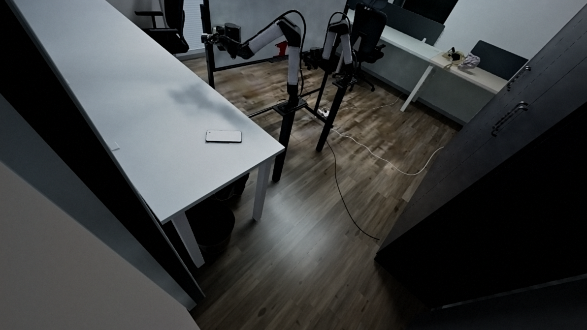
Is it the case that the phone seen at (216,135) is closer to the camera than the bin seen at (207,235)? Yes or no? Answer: Yes.
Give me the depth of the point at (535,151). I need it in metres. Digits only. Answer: 0.70
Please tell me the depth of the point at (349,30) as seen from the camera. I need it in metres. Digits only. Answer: 1.40
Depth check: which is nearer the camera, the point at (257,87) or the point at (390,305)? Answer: point at (390,305)
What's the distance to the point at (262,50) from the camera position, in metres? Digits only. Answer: 1.45
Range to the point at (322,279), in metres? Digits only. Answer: 1.41
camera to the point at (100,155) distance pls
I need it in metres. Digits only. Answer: 0.33
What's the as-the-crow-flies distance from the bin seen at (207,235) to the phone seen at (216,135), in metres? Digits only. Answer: 0.79
